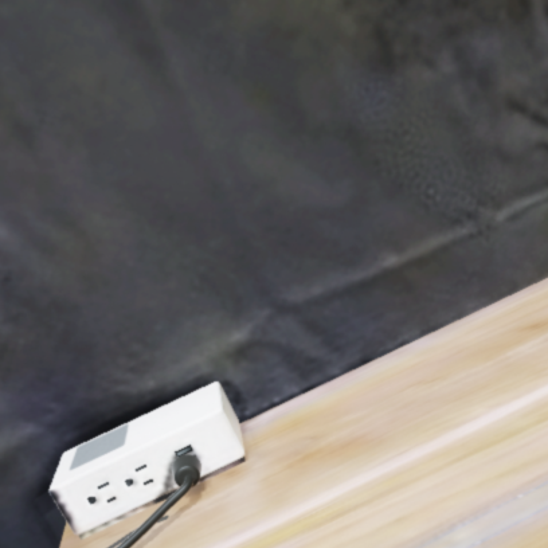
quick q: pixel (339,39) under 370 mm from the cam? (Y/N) N.
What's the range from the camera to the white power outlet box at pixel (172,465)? Roughly 576 mm.
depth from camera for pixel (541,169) Roughly 643 mm.
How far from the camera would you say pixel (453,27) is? Roughly 616 mm.
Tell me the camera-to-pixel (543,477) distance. Roughly 414 mm.
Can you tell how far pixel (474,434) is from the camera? Roughly 484 mm.
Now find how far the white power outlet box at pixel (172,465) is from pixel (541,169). Roughly 387 mm.
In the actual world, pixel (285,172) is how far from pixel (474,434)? Roughly 252 mm.
